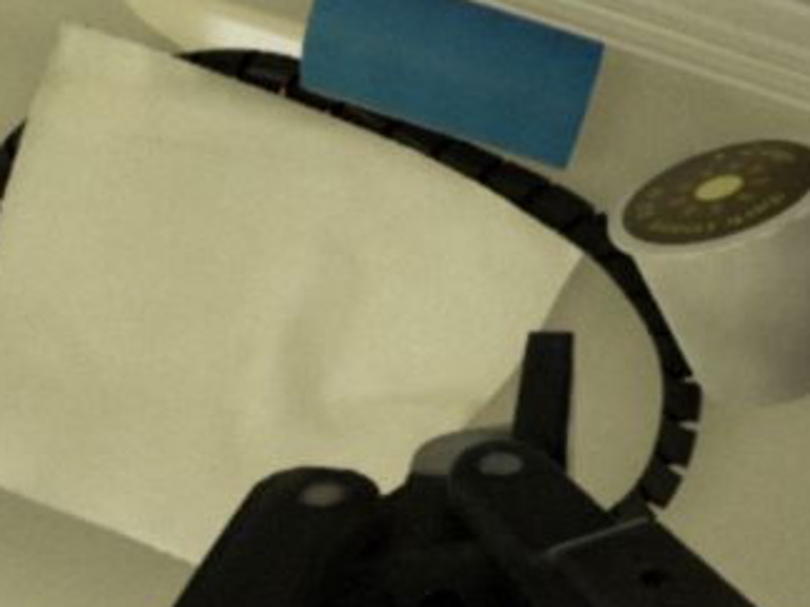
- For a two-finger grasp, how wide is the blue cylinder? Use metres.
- Best guess: 0.028m.
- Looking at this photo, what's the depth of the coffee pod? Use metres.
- Depth: 0.210m.
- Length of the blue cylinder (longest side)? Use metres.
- Probably 0.059m.
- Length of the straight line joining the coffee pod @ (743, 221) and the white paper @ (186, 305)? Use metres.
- They're about 0.136m apart.
